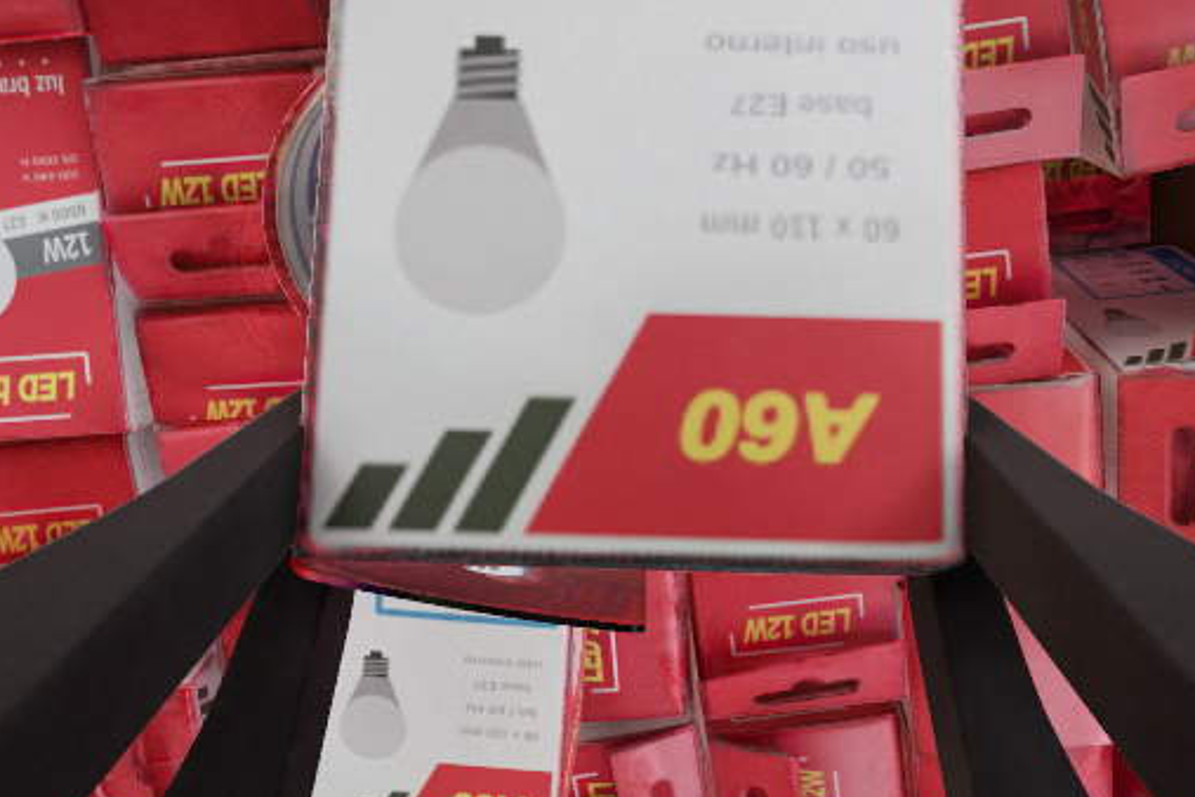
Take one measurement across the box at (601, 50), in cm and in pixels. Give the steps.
Actual size ≈ 5.9 cm
Opposite edges: (327, 43), (963, 60)
Size in pixels = √((963 - 327)² + (60 - 43)²) = 636 px
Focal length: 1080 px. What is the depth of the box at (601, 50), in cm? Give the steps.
Depth = focal length × actual size / size in pixels = 1080 × 5.9 / 636 = 10.0 cm
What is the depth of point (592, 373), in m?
0.096
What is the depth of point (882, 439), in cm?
9.5
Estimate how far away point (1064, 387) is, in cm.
28.7
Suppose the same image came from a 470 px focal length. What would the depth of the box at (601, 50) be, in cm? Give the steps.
Depth = focal length × actual size / size in pixels = 470 × 5.9 / 636 = 4.4 cm
